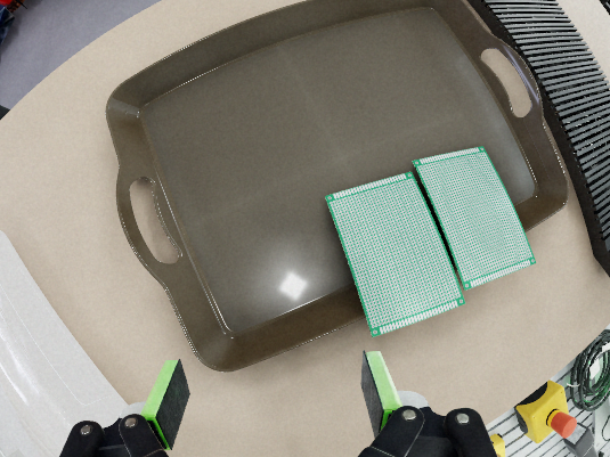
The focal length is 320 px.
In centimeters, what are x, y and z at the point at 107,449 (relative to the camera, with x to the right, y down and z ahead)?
(-7.2, 7.9, 7.8)

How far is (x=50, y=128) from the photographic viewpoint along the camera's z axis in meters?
0.27

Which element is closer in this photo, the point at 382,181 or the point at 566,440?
the point at 382,181

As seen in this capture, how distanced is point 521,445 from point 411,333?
41.7 cm

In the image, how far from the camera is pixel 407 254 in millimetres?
239

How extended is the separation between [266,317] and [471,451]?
8.00 inches

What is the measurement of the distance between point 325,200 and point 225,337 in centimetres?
14.4

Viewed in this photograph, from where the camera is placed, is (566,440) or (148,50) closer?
(148,50)

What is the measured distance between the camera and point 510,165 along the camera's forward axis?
272 millimetres

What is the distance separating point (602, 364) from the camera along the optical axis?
373 millimetres

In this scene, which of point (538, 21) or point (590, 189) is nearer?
point (590, 189)

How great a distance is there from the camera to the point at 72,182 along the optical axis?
267 mm

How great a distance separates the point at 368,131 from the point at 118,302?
0.922ft

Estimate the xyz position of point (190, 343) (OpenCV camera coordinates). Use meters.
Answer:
(-0.090, 0.090, 0.225)

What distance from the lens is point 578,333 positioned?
0.26m

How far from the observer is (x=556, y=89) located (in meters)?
0.27

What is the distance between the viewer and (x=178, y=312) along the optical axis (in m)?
0.23

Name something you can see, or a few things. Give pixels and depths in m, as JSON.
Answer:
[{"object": "white translucent box", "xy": [24, 383], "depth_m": 0.238}, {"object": "black pcb rack", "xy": [539, 34], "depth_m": 0.269}, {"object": "dark serving tray", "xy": [230, 194], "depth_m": 0.264}, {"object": "green pcb", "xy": [372, 238], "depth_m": 0.246}]
